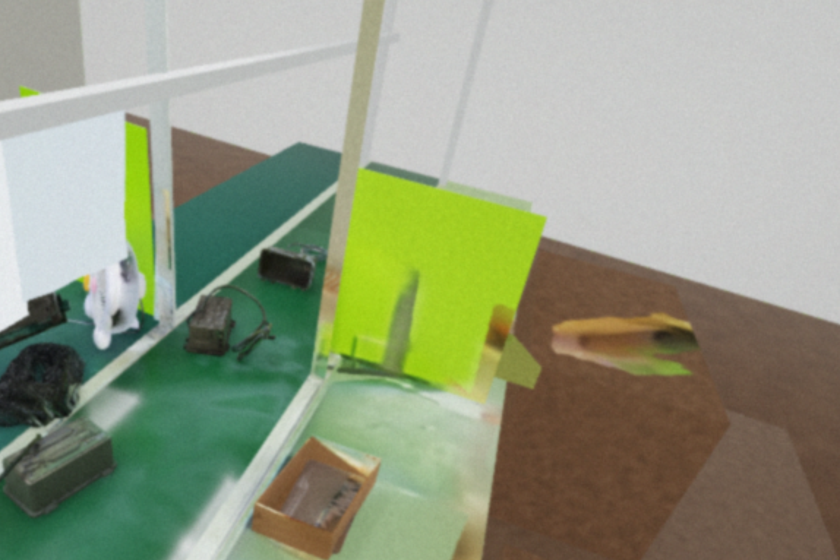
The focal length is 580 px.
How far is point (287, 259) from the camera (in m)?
1.912
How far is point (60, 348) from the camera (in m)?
1.339
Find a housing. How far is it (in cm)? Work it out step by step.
Location: (75, 468)
Edge pixels: (40, 438), (76, 493)
Apparent size = sqrt((76 - 40)^2 + (493 - 438)^2) = 66 px
Actual size: about 12.0 cm
Distance from the camera = focal length * actual size / apparent size = 580 * 12.0 / 66 = 105.5 cm
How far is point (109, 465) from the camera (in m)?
1.132
